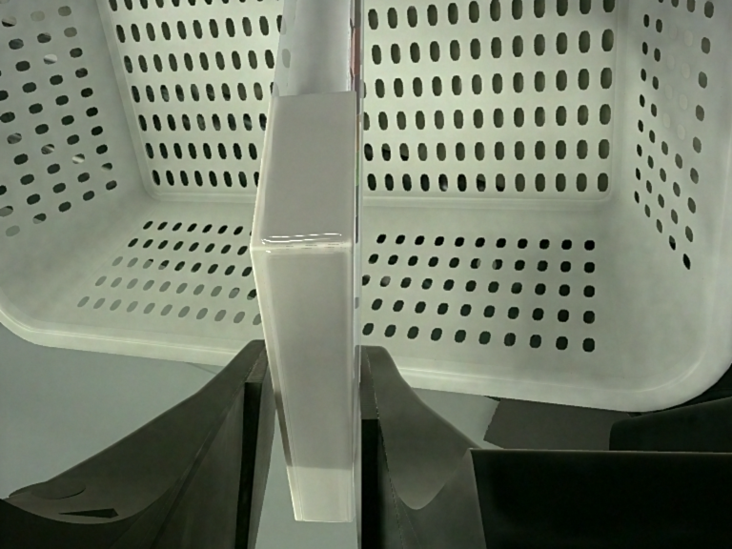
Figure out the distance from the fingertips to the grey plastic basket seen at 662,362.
I estimate 0.167 meters.
